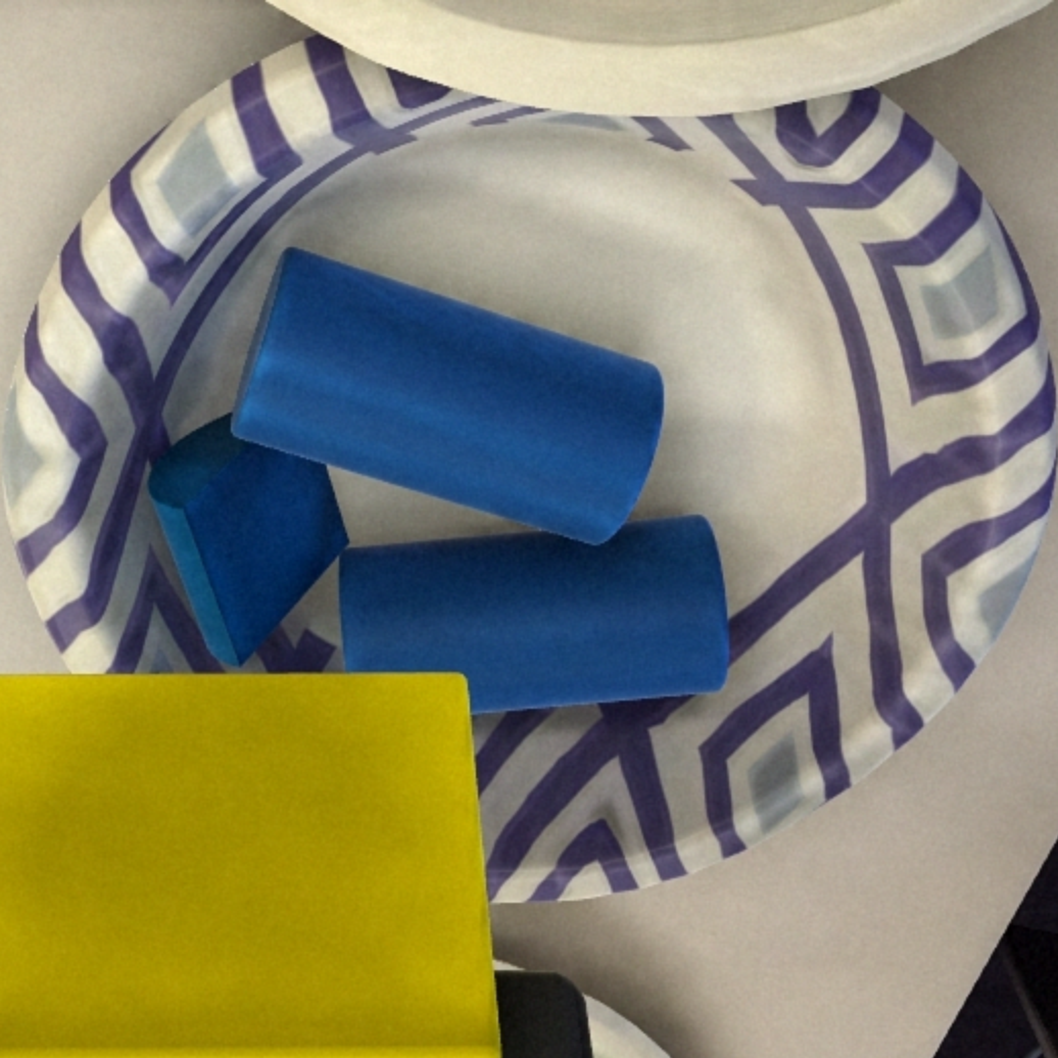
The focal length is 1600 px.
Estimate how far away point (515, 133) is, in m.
0.229
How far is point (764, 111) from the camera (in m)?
0.196
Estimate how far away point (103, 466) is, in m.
0.236
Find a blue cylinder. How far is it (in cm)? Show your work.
Pixel: (489, 393)
Opposite edges: (253, 338), (651, 467)
Size in the image = √((651 − 253)² + (467 − 338)²) = 418 px
Real size ≈ 6.1 cm
Distance = focal length × real size / size in the image = 1600 × 6.1 / 418 = 23.3 cm
